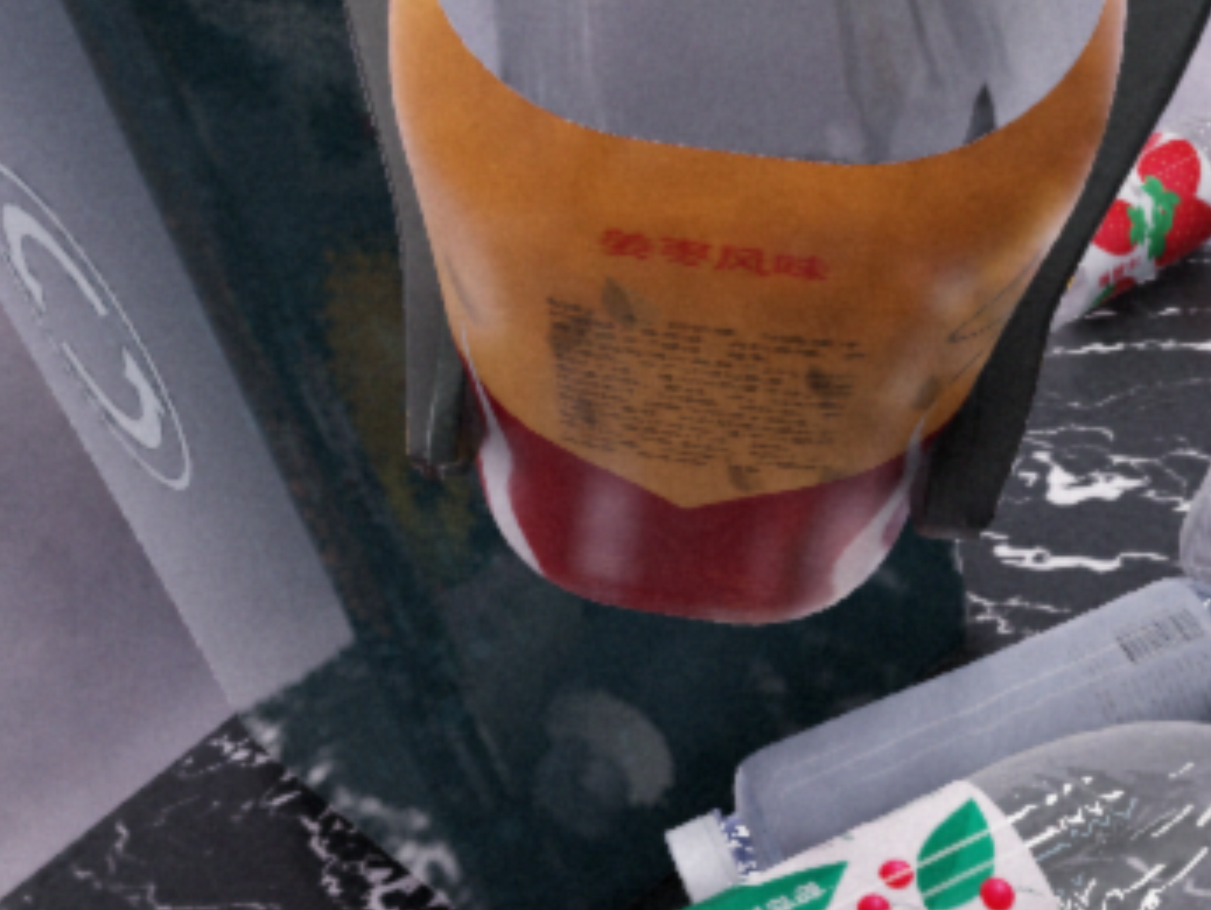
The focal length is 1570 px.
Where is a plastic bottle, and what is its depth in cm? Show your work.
Pixel: (701, 138)
Edges: (388, 19), (1116, 82)
Span in pixels = sqrt((1116 - 388)^2 + (82 - 19)^2) = 731 px
Real span: about 6.0 cm
Depth = focal length * real span / span in pixels = 1570 * 6.0 / 731 = 12.9 cm
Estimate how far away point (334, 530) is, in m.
0.417
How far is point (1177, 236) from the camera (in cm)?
77.6
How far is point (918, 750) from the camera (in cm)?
45.5
